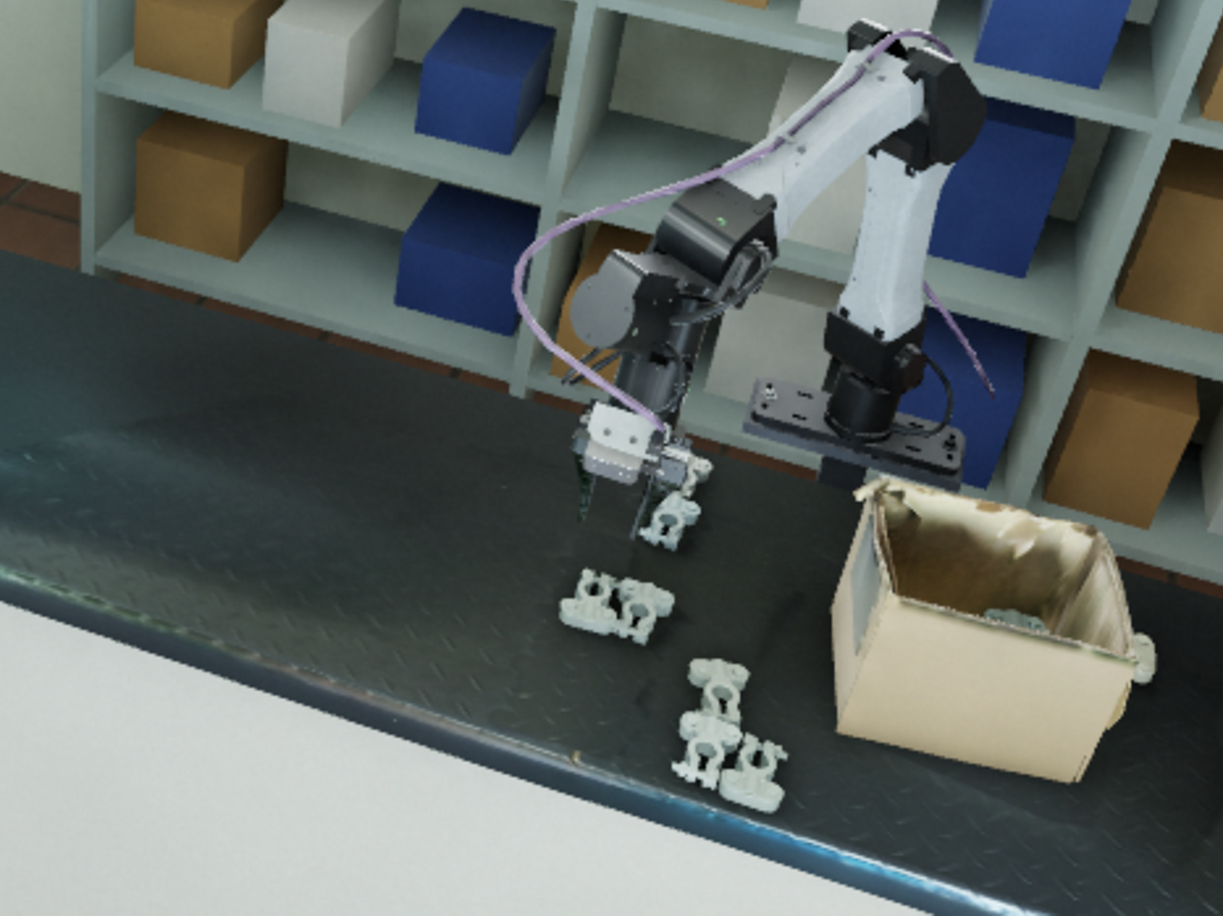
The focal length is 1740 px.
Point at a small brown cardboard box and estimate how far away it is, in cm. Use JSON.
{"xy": [893, 602], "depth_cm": 130.3}
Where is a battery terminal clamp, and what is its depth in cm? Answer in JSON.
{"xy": [746, 786], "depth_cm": 130.6}
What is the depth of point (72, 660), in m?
1.51
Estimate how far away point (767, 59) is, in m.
3.19
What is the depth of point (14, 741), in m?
1.60
